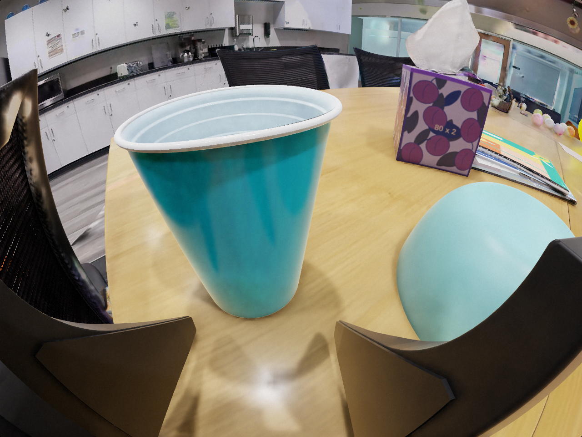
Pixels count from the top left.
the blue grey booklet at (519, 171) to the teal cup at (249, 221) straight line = 470 millimetres.
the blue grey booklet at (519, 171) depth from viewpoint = 300 millimetres.
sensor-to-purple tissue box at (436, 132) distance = 274 millimetres.
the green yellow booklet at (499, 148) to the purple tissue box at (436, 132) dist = 228 millimetres.
